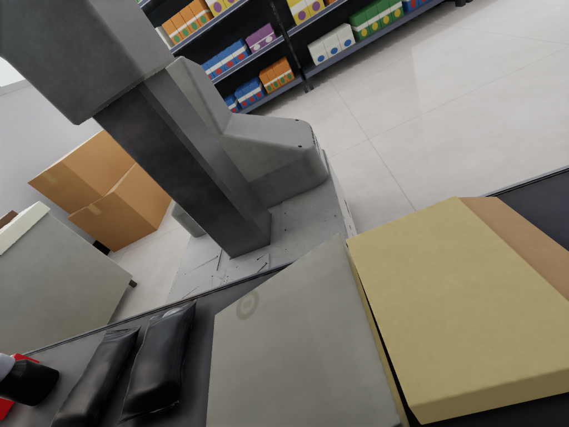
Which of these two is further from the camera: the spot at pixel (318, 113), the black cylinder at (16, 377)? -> the spot at pixel (318, 113)
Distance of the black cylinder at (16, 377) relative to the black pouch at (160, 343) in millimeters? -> roughly 201 mm
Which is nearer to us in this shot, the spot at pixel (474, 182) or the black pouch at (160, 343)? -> the black pouch at (160, 343)
